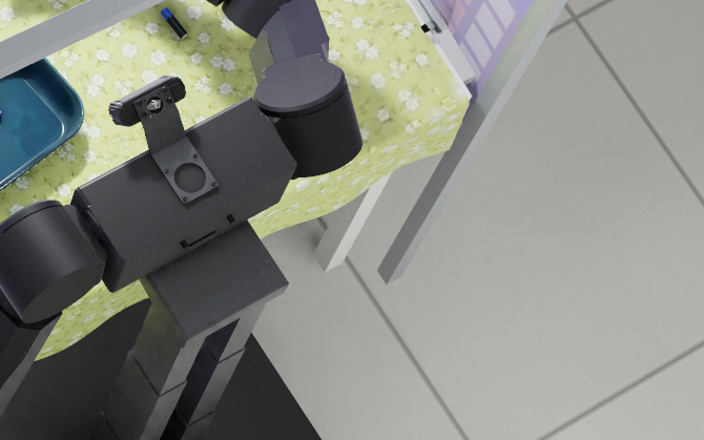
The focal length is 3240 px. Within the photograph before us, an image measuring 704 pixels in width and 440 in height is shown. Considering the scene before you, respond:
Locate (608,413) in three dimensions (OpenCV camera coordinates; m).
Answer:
(0.423, 0.319, 5.357)

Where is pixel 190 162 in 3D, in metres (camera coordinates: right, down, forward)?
(-0.200, -0.071, 4.012)

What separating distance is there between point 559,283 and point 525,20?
1.033m

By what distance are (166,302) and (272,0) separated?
53.1 centimetres

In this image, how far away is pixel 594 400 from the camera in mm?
5360

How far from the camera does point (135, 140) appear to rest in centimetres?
455.8

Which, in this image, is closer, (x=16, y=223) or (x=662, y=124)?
(x=16, y=223)

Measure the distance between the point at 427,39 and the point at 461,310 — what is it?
78.5 cm

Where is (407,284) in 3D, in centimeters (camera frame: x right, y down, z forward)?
(9.1, 10.6, 537.0)

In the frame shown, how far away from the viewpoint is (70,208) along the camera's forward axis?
13.097 ft

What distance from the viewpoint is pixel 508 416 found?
531.9 centimetres

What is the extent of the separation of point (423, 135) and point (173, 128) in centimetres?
77.4

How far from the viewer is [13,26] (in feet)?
15.042

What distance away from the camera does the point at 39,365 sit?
493.2cm

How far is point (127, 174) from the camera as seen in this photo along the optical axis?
3992 mm

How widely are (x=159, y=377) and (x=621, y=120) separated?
1.531 m

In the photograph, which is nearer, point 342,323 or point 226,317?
point 226,317

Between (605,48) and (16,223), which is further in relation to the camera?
(605,48)

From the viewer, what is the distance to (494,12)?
4571mm

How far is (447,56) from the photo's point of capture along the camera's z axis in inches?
185.75

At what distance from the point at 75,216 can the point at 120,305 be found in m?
0.620
